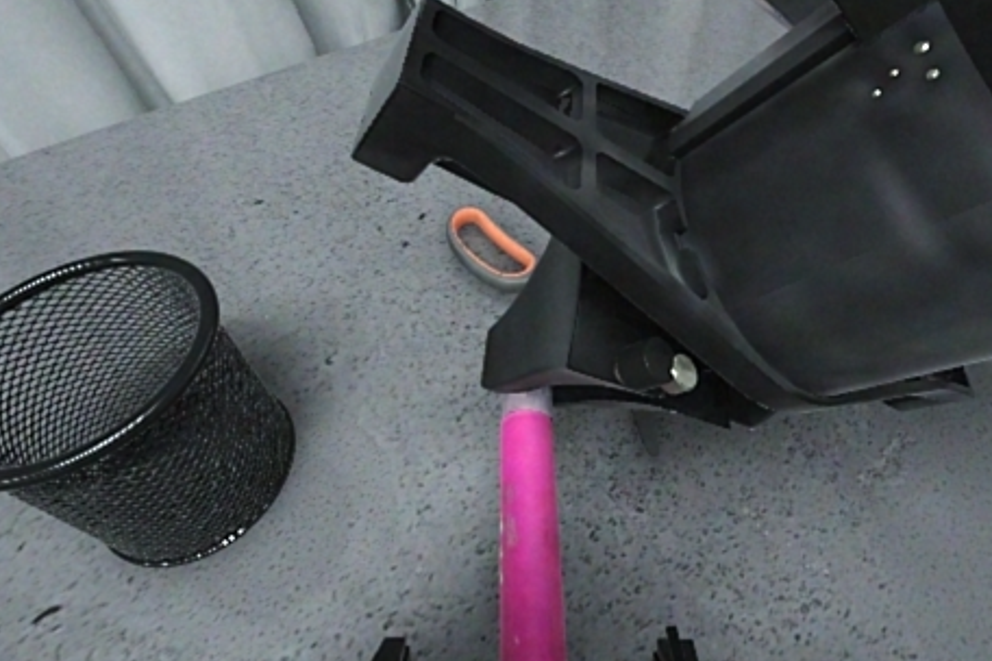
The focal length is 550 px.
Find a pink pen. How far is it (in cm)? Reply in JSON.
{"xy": [538, 655], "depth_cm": 11.8}
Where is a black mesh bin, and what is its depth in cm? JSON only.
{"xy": [249, 442], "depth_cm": 21.3}
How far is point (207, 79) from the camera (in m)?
0.462
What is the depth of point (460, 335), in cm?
29.2
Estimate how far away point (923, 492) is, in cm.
23.2
